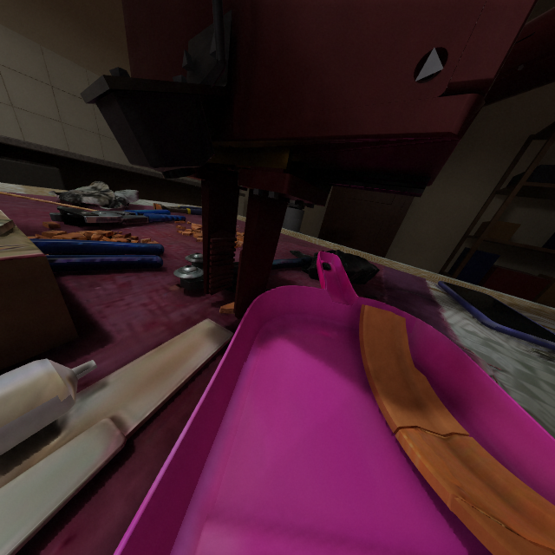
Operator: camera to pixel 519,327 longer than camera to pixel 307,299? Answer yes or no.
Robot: Yes
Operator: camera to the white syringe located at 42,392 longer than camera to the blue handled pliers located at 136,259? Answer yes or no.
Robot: No
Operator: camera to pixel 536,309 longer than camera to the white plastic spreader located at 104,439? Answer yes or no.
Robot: Yes
